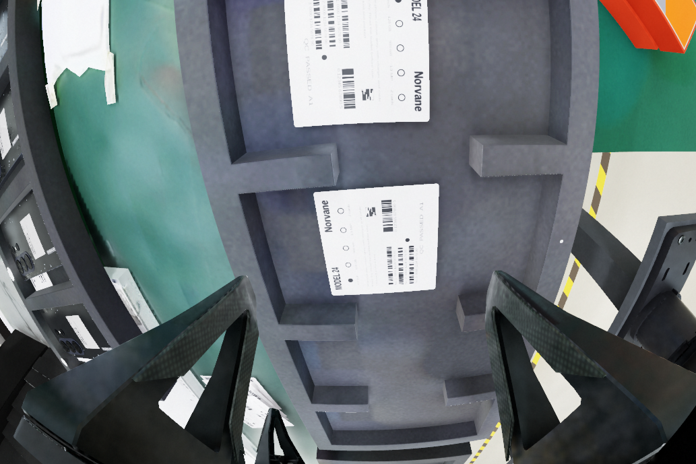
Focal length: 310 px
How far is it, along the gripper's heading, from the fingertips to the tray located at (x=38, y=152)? 3.0 inches
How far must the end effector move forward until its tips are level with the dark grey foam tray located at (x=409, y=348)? 2.9 inches
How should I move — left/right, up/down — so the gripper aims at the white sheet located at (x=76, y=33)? left: 8.4 inches / up: 4.8 inches
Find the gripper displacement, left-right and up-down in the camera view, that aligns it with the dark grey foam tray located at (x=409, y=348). right: 1.4 inches / down: 5.7 inches
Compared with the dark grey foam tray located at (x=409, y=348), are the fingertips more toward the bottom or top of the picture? top
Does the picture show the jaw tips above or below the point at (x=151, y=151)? below
